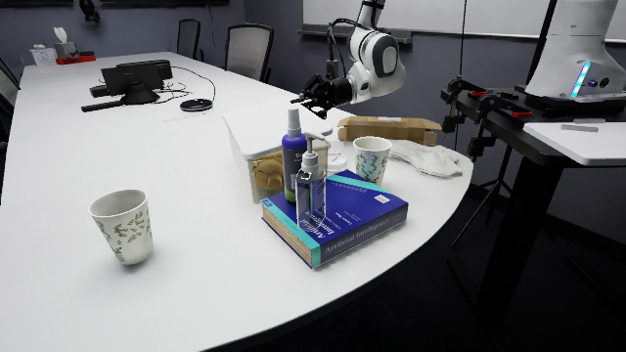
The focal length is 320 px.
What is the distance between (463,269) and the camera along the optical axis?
142.8 cm

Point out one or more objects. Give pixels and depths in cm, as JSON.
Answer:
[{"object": "blue artificial intelligence book", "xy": [346, 210], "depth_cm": 61.4}, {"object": "paper cup", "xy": [134, 224], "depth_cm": 51.8}, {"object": "black tablet", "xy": [122, 83], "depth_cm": 144.8}, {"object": "transparent bottle", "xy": [309, 195], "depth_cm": 52.0}, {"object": "crumpled white cloth", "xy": [400, 150], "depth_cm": 90.2}]

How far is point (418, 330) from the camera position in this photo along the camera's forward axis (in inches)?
48.27

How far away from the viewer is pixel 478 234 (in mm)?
1743

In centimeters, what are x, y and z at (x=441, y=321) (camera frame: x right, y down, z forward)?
(50.8, 57.4, 126.3)

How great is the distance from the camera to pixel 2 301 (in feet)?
1.591

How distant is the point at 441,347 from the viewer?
1.166 m

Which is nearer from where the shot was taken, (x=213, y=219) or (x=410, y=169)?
(x=213, y=219)

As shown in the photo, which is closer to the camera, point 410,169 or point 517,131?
point 517,131

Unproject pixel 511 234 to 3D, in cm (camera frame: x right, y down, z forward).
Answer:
(62.5, 18.4, 100.8)

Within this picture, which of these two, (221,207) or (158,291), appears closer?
(158,291)

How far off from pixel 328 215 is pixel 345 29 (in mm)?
2260

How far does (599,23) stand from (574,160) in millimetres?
353

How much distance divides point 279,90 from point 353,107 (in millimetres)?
1129

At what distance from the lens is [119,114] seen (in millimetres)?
1340

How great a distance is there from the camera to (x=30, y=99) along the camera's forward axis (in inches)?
62.60

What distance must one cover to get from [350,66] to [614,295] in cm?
210.2

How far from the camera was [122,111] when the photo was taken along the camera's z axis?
1378 millimetres
